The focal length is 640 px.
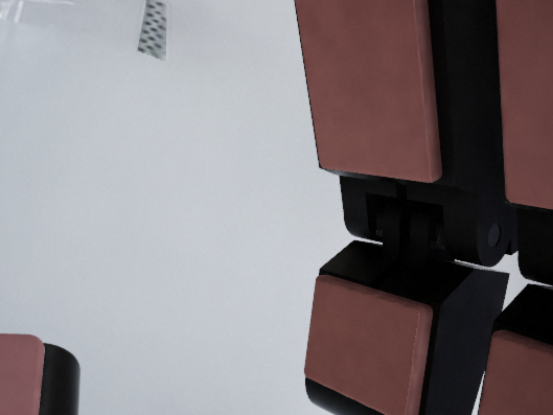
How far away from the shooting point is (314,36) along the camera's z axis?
100 millimetres

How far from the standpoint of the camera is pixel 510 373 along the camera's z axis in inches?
3.50

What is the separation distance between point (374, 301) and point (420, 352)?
0.011 m

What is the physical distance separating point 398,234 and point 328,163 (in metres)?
0.018

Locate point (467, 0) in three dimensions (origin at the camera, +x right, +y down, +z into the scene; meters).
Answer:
(0.026, -0.029, 0.088)

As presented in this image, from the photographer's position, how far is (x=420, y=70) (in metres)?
0.088

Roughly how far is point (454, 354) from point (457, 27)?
1.98 inches

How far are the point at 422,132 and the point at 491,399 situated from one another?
0.129 ft

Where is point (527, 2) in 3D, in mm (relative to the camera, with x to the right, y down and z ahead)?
(30, -24, 76)

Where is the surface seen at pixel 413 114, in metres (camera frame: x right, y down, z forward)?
(0.020, -0.013, 0.091)

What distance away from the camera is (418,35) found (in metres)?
0.086

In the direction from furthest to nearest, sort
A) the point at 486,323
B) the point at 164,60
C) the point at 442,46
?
the point at 164,60 > the point at 486,323 > the point at 442,46

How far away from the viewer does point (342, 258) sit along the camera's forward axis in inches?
4.58

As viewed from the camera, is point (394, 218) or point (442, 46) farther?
point (394, 218)

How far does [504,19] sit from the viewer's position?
0.258 feet

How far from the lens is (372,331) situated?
0.339ft

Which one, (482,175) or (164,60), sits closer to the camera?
(482,175)

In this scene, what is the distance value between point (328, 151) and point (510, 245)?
3.4cm

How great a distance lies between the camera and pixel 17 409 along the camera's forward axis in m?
0.096

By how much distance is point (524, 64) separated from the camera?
3.10 inches

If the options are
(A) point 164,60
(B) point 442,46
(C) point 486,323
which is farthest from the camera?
(A) point 164,60
